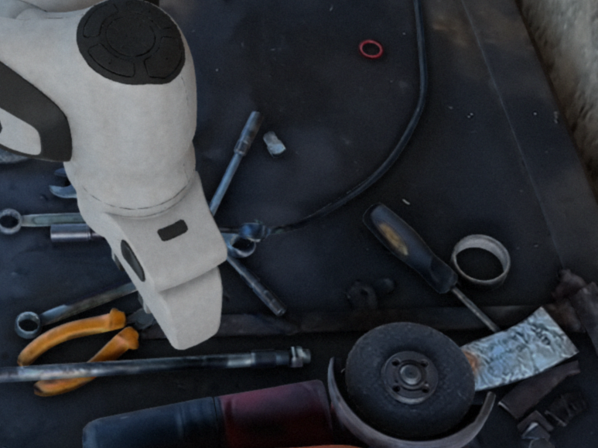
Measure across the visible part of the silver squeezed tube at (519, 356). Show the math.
Real span ≈ 4.5 cm
Endpoints: (506, 329), (529, 376)
Span in the image = sqrt((529 - 506)^2 + (376 - 329)^2) = 52 px
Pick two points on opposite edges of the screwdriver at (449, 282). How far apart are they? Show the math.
Real span ≈ 15.9 cm
Endpoints: (367, 209), (500, 328)
Span in the image = sqrt((500 - 367)^2 + (328 - 209)^2) = 178 px
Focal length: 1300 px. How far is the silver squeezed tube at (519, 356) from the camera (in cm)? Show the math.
Depth = focal length * real span / span in the image = 1300 * 4.5 / 52 = 112.5 cm
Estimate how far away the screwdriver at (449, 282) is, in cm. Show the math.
Depth = focal length * real span / span in the image = 1300 * 15.9 / 178 = 116.1 cm
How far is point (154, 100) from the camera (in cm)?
82.9
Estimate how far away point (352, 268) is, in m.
1.172
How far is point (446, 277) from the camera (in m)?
1.142
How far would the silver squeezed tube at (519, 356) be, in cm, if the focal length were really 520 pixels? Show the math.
Depth = focal length * real span / span in the image = 520 * 4.5 / 52 = 45.0 cm
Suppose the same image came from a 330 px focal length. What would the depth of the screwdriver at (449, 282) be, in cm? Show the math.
Depth = focal length * real span / span in the image = 330 * 15.9 / 178 = 29.5 cm
